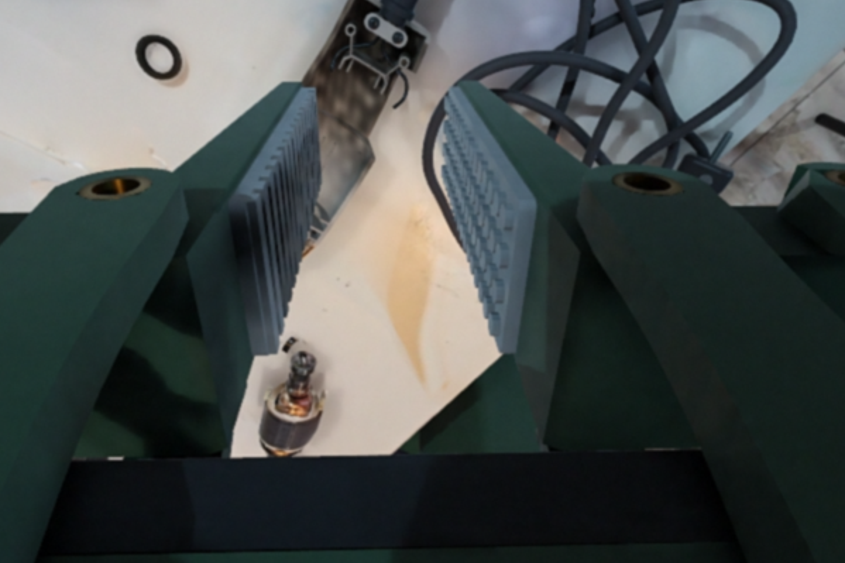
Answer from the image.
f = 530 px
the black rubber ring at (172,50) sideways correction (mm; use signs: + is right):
-105
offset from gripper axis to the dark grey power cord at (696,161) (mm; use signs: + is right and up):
+162, -53
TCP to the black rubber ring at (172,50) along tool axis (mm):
174
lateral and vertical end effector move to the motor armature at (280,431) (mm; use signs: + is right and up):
-71, -245
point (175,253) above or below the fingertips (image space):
below
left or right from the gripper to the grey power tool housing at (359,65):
left
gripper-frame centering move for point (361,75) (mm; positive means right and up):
-9, -14
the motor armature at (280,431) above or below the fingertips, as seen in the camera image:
below
